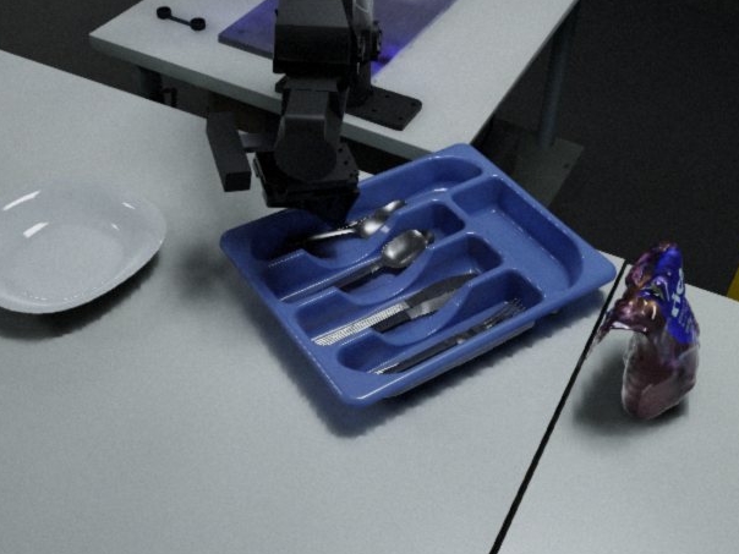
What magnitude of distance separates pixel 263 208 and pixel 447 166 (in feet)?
0.76

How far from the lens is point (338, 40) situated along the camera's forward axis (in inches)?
31.72

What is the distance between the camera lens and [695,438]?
34.16 inches

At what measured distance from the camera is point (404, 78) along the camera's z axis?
4.232ft

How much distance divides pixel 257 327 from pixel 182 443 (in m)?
0.16

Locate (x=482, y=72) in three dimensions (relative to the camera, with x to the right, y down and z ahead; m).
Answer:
(0.164, -0.297, 1.305)

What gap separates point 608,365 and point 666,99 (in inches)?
76.13

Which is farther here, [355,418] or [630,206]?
[630,206]

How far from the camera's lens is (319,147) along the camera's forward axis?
0.81 m

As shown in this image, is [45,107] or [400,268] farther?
[45,107]

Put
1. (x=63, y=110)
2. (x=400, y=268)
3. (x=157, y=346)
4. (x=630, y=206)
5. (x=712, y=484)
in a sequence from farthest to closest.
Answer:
(x=630, y=206) → (x=63, y=110) → (x=400, y=268) → (x=157, y=346) → (x=712, y=484)

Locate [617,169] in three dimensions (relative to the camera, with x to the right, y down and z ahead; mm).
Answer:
(663, -288, 2398)

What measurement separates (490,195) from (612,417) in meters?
0.33

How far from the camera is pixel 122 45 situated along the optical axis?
133.6 centimetres

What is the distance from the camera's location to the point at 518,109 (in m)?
2.60

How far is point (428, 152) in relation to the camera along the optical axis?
1.17 meters

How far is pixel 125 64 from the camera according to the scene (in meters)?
2.74

